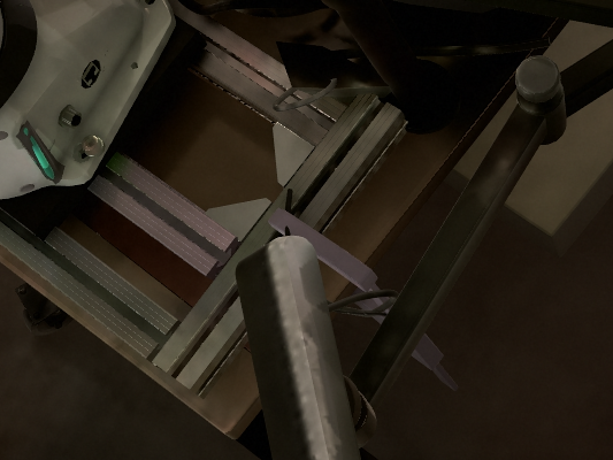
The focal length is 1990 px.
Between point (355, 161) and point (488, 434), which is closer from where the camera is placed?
point (355, 161)

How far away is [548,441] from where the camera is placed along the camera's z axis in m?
2.196

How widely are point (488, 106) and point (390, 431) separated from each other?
79.5 cm

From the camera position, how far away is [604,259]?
2.249 m

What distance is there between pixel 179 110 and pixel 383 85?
7.58 inches

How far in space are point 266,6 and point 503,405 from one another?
826 millimetres

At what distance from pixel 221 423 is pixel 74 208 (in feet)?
0.717

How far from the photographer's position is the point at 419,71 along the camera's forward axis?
1.459 metres

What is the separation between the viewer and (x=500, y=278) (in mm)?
2270

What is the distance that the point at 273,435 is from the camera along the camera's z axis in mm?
1043

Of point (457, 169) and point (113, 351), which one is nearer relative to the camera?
point (457, 169)

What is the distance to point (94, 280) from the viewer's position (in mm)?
1511

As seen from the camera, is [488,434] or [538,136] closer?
[538,136]

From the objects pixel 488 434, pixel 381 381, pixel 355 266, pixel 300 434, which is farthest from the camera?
pixel 488 434

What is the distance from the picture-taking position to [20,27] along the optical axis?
1.428 meters

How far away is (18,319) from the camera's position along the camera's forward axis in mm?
2398

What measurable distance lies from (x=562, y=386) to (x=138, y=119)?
831mm

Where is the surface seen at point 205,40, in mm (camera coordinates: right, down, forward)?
(-80, -149, 1568)

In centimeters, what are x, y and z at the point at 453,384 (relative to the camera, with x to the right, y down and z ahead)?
(12.6, 13.2, 170.1)

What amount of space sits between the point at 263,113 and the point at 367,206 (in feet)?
0.354

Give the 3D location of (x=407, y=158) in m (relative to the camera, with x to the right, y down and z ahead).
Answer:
(0.077, -0.055, 1.519)

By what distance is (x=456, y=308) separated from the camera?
7.452 ft

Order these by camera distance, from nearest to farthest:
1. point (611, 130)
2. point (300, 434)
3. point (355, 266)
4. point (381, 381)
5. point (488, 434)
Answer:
point (300, 434), point (381, 381), point (355, 266), point (611, 130), point (488, 434)
